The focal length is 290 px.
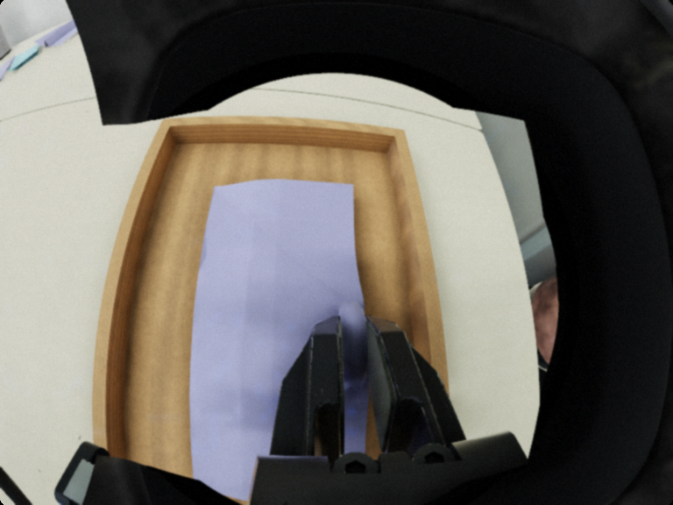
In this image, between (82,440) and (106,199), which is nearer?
(82,440)

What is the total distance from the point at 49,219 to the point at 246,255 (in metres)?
0.168

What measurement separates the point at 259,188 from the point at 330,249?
0.048 metres

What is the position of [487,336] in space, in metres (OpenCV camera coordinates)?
(0.091, 0.050, 0.152)

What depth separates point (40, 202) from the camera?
0.135 m

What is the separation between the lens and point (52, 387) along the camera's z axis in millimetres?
94

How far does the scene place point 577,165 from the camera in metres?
0.013

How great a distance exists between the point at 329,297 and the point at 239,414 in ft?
0.196

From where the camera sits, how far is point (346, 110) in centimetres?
21.2

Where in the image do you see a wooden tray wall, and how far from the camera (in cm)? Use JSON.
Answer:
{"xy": [104, 437], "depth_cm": 7.7}

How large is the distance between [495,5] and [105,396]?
0.155 meters

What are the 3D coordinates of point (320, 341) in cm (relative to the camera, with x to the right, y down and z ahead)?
(-0.4, 2.4, 7.6)

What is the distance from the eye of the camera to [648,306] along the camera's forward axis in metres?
0.012

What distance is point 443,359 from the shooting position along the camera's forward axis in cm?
11.8

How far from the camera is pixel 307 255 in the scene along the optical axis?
0.129m

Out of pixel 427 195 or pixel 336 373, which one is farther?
pixel 427 195

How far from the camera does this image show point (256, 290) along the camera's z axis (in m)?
0.117

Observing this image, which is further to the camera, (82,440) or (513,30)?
(82,440)
